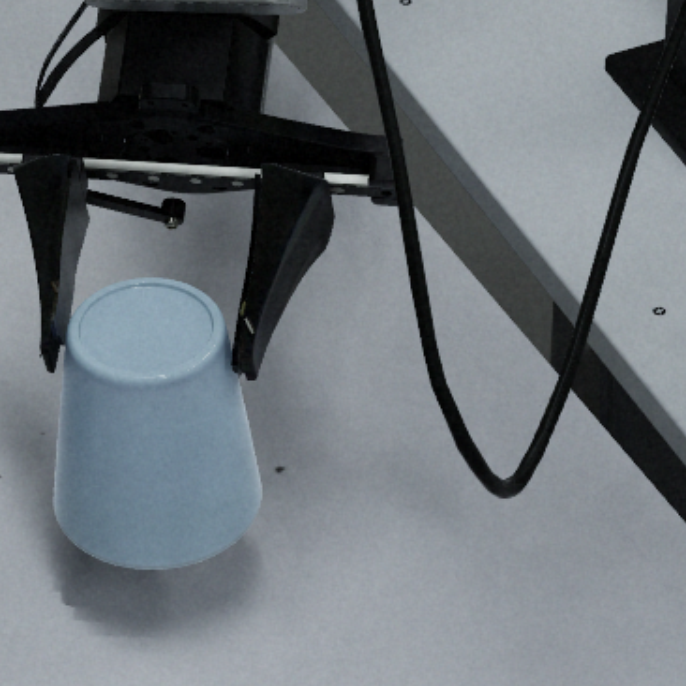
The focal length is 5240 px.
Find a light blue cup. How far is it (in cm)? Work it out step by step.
Pixel: (135, 493)
Opposite edges: (158, 277), (158, 569)
Size in pixels = 569 - 277 = 292 px
Physical size ~ 10.3 cm
Depth = focal length * physical size / size in pixels = 5240 * 10.3 / 292 = 184.8 cm
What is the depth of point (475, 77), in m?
2.128
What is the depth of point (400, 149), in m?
1.548
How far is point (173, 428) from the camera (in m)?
1.816
